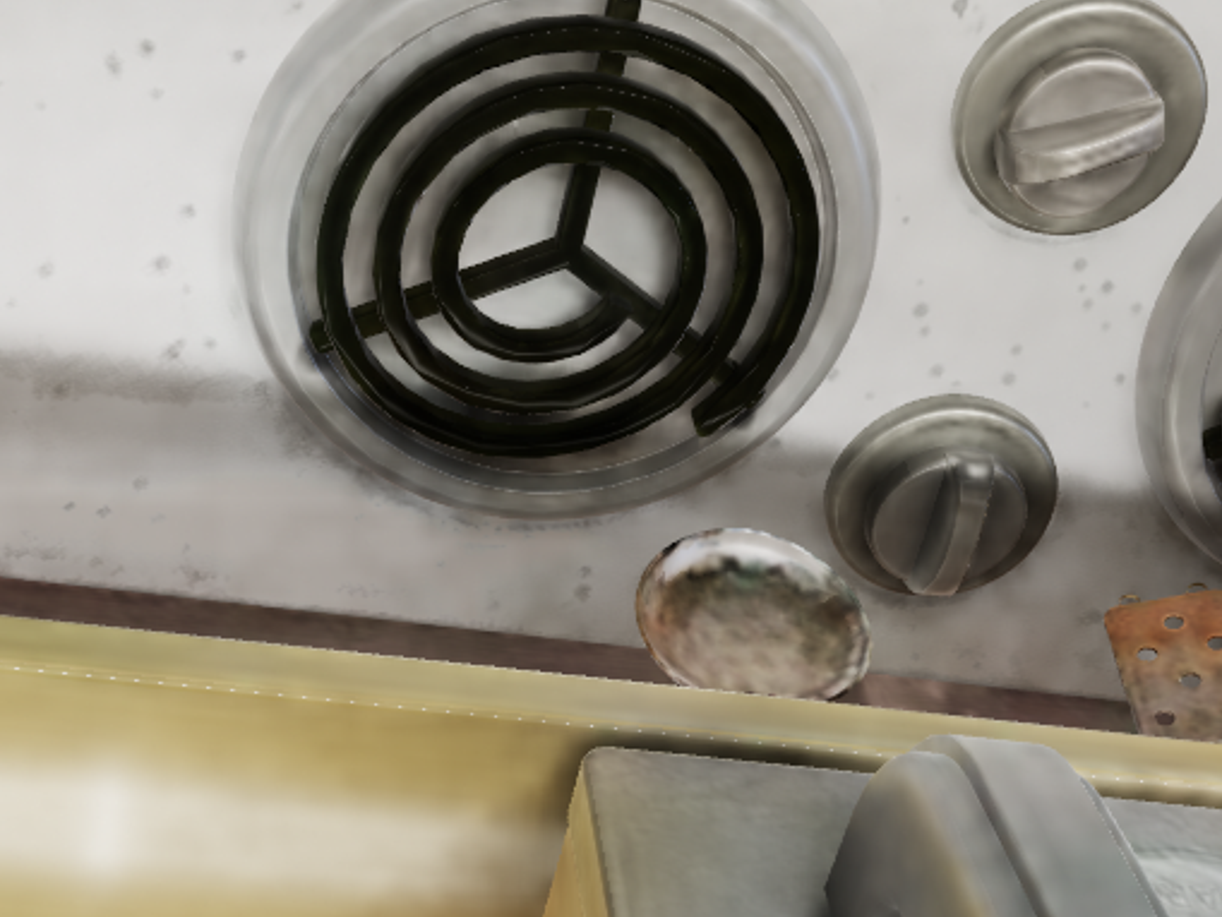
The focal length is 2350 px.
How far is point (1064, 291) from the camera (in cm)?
51.5
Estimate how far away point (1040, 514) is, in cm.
54.3
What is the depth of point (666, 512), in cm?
53.9
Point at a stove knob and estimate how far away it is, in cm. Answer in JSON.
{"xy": [1064, 147], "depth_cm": 47.3}
